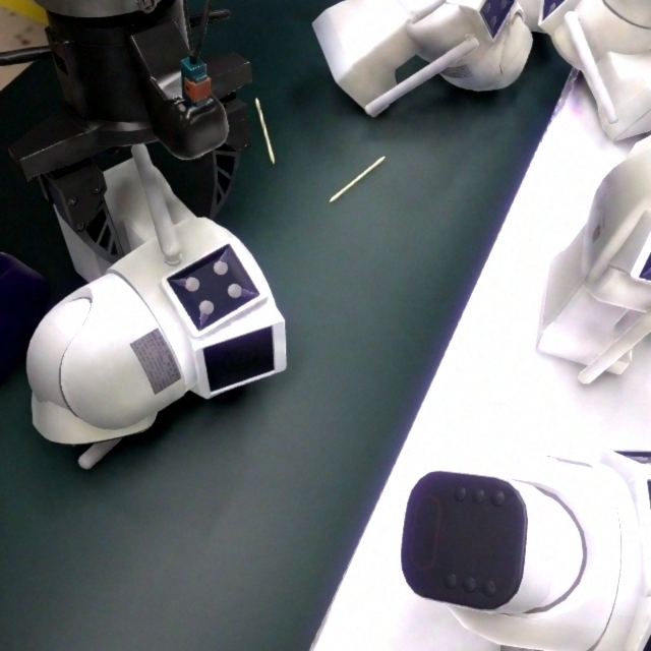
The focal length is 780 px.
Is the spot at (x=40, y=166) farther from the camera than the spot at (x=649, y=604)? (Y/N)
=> Y
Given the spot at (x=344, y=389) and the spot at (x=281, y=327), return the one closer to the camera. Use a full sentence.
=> In the comparison between the spot at (x=344, y=389) and the spot at (x=281, y=327), the closer to the camera is the spot at (x=281, y=327).
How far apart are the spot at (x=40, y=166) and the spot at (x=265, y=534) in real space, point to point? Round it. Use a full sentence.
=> The spot at (x=265, y=534) lies at a distance from the spot at (x=40, y=166) of about 0.26 metres.
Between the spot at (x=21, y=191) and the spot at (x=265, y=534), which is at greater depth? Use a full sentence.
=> Out of the spot at (x=21, y=191) and the spot at (x=265, y=534), the one further from the camera is the spot at (x=21, y=191).
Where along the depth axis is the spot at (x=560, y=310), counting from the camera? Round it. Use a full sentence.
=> From the lens, the spot at (x=560, y=310) is about 0.55 metres away.
